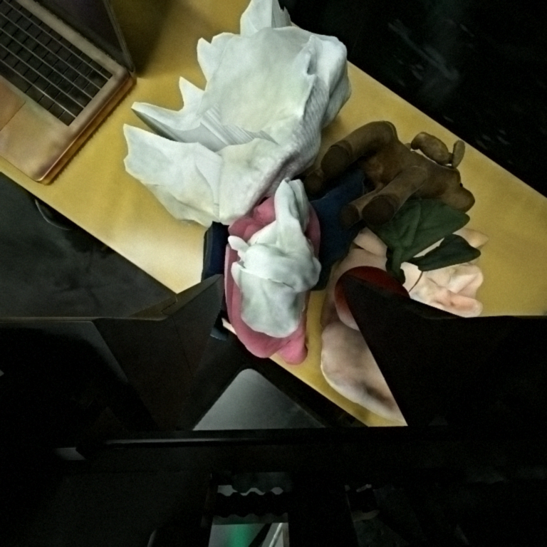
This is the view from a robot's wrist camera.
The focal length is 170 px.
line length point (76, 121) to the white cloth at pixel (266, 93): 30.1 cm.
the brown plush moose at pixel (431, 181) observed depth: 20.6 cm.
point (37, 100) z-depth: 24.7 cm.
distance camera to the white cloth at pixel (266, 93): 15.4 cm.
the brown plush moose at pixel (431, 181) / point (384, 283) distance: 14.9 cm.
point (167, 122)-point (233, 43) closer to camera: Point (233, 43).
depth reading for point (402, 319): 6.7 cm.
